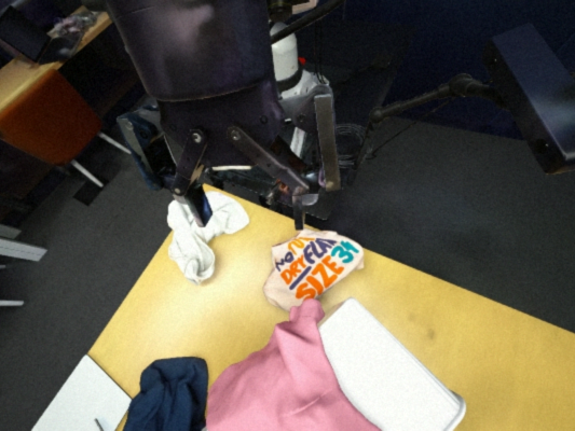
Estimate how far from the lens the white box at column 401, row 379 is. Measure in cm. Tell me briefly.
Estimated at 27.4 centimeters.
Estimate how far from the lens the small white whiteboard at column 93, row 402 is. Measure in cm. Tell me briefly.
Estimated at 51.1 centimeters.
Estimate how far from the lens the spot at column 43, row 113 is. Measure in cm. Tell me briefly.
Estimated at 119.2 centimeters.
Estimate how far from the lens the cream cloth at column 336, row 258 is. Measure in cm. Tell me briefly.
Estimated at 55.7 centimeters.
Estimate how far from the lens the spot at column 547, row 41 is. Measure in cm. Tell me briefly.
Estimated at 112.4 centimeters.
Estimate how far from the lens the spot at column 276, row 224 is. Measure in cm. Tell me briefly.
Estimated at 67.3 centimeters.
